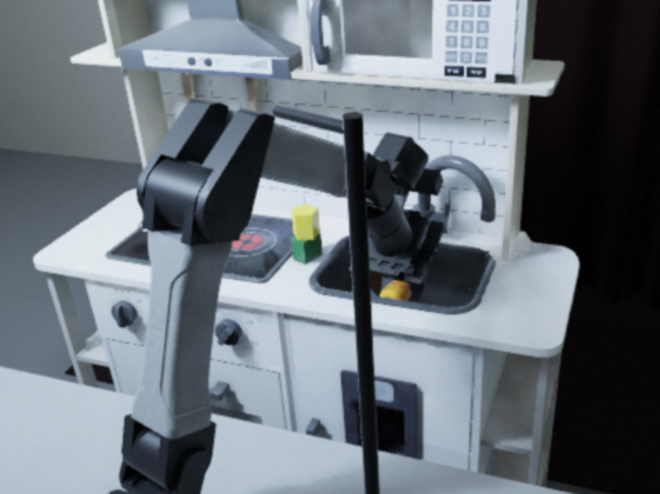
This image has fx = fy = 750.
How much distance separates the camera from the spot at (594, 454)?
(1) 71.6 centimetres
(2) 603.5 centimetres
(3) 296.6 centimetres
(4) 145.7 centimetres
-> 4
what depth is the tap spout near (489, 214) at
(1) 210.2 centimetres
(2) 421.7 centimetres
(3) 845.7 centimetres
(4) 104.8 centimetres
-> 4
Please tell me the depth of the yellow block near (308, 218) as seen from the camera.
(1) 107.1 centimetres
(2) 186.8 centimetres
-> 1
